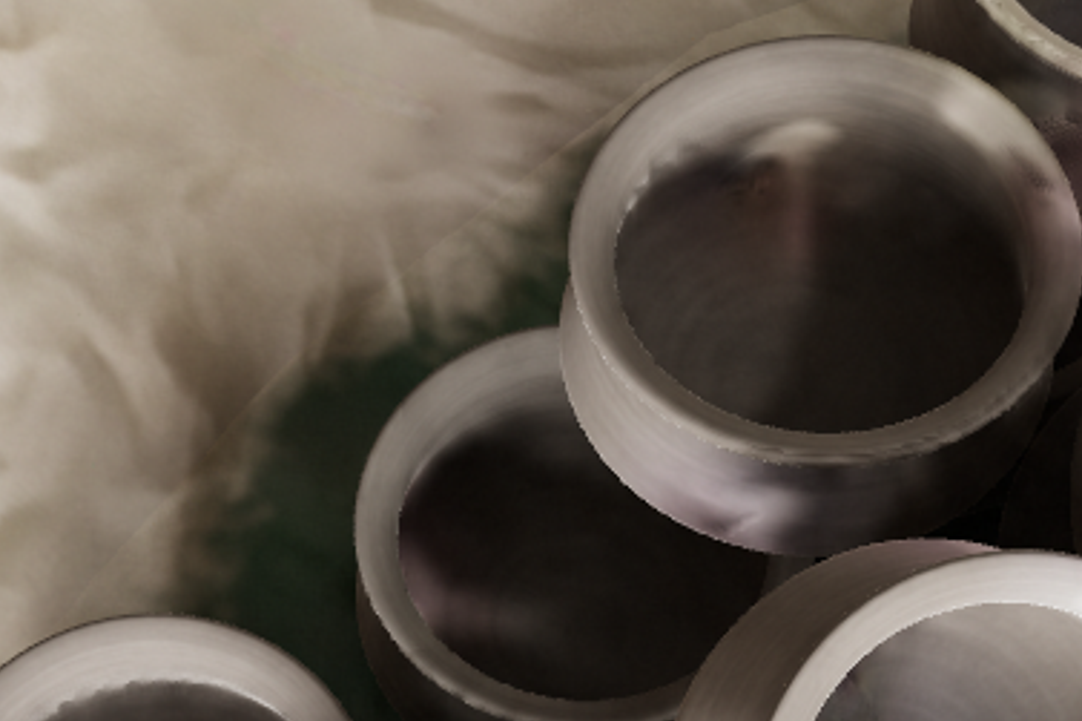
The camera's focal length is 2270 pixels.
Let's figure out how wide the grey pot located at (784, 193) is. ~6.8 inches.
Estimate depth: the grey pot located at (784, 193). ~35.1 inches.
